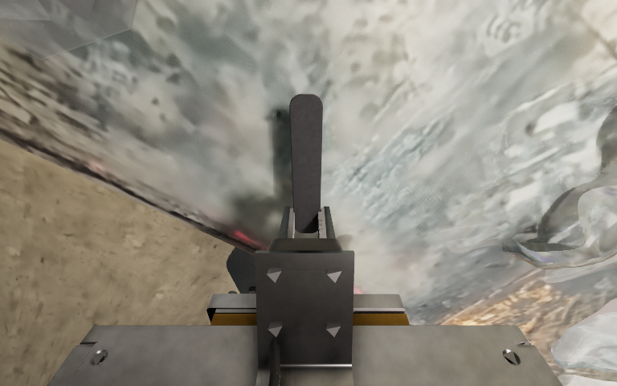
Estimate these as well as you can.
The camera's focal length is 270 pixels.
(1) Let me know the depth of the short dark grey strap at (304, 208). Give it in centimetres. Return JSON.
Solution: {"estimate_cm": 16.8}
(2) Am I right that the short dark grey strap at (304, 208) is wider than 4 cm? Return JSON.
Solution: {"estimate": false}
